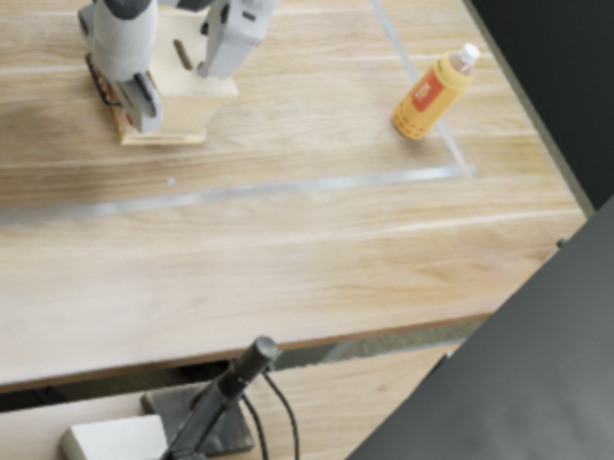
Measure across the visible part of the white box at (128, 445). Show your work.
Physical size ≈ 14.4 cm
Opposite edges: (67, 455), (166, 439)
Size in pixels = √((166 - 67)² + (455 - 439)²) = 100 px
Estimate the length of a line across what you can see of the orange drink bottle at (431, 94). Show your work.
Physical size ≈ 7.2 cm
Opposite edges: (416, 81), (449, 110)
Size in pixels = √((449 - 416)² + (110 - 81)²) = 44 px
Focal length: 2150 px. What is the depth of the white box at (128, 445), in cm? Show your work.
Distance from the camera = focal length × physical size / size in pixels = 2150 × 14.4 / 100 = 309.6 cm
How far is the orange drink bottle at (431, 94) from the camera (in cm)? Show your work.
Distance from the camera = focal length × physical size / size in pixels = 2150 × 7.2 / 44 = 351.8 cm
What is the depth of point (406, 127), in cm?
359.2
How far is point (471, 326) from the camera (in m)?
4.741
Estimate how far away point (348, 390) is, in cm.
322.9
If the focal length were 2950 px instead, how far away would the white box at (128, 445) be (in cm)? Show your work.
Distance from the camera = focal length × physical size / size in pixels = 2950 × 14.4 / 100 = 424.8 cm
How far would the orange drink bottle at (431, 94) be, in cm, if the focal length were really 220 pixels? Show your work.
Distance from the camera = focal length × physical size / size in pixels = 220 × 7.2 / 44 = 36.0 cm
